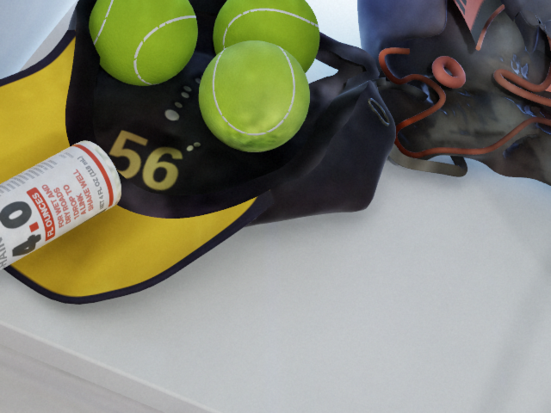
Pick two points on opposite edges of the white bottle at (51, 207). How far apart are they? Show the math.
Physical size ≈ 4.0 cm
Edges: (29, 168), (65, 233)
Apparent size = √((65 - 29)² + (233 - 168)²) = 74 px
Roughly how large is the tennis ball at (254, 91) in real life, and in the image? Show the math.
Physical size ≈ 6.4 cm
Edges: (254, 40), (254, 152)
Apparent size = 152 - 40 = 112 px
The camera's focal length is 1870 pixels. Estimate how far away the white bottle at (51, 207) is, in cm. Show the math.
Distance = focal length · physical size / apparent size = 1870 · 4.0 / 74 = 101.1 cm
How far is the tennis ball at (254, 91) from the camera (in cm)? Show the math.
Distance = focal length · physical size / apparent size = 1870 · 6.4 / 112 = 106.9 cm
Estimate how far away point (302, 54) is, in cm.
112.2
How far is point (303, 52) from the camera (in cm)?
112.2
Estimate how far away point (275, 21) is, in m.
1.11
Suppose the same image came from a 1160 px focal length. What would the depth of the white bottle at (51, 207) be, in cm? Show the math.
Distance = focal length · physical size / apparent size = 1160 · 4.0 / 74 = 62.7 cm
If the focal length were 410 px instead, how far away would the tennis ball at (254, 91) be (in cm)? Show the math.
Distance = focal length · physical size / apparent size = 410 · 6.4 / 112 = 23.4 cm
